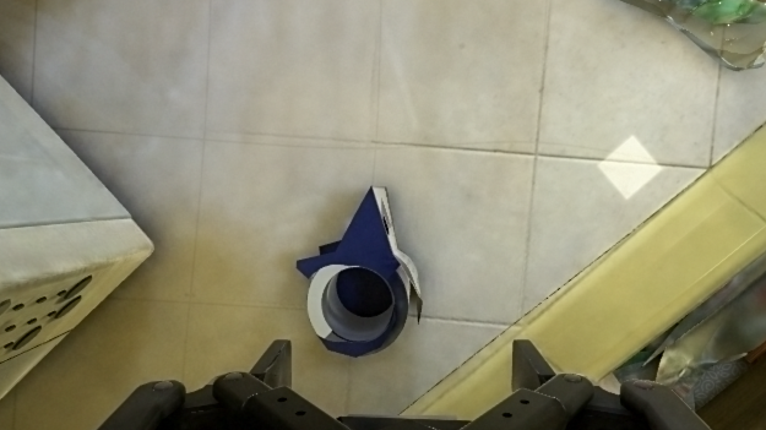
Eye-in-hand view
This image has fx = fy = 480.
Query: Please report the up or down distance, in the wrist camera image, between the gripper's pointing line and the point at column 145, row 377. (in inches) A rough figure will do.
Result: down 2 inches
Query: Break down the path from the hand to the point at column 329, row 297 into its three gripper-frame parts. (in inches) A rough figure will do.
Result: left 2 inches, then up 0 inches, then forward 3 inches
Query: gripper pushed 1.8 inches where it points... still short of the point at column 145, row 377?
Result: yes
